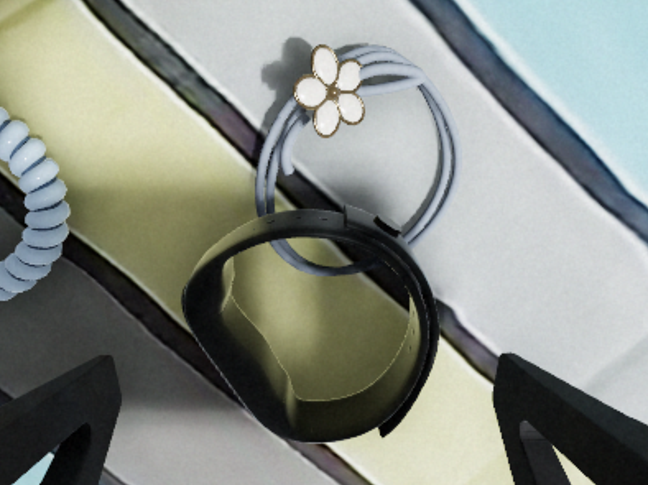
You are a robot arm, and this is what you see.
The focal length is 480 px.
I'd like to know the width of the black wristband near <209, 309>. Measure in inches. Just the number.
2.1
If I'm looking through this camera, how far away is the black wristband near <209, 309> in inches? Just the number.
4.3
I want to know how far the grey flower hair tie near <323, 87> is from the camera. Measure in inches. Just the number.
4.1
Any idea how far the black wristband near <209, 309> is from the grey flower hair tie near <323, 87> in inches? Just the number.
2.2
